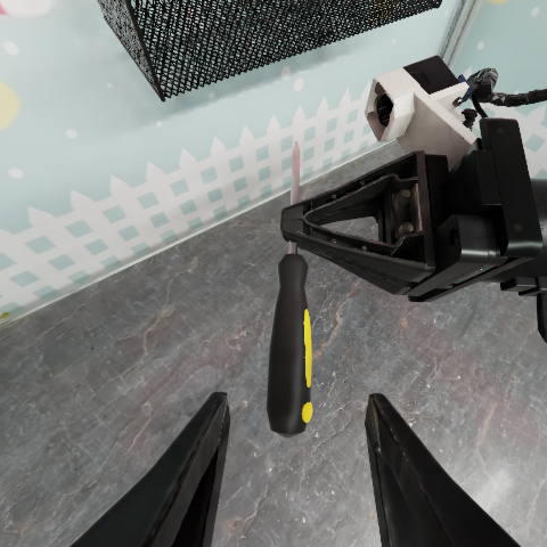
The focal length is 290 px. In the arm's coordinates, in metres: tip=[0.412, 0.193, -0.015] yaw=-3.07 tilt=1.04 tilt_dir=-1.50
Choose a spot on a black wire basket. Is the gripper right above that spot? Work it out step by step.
Black wire basket: pixel (115, 11)
Spot straight below the gripper: (293, 418)
Gap right in the image: about -0.154 m
Gap up in the image: about 0.303 m
Image right, in the arm's axes = (cos(yaw), sin(yaw)) = (cos(-3.07), sin(-3.07)) = (-0.997, -0.072)
Image up, in the arm's axes = (-sin(yaw), cos(yaw)) = (0.072, -0.997)
Move = gap right * image right + gap up * image up = -0.154 * (-0.997, -0.072) + 0.303 * (0.072, -0.997) = (0.175, -0.291) m
New position = tip + move = (0.412, 0.193) + (0.175, -0.291) = (0.587, -0.098) m
Length of the move = sqrt(0.175^2 + (-0.291)^2) = 0.340 m
Lined up (within 0.02 m)? 0.340 >= 0.02, so no
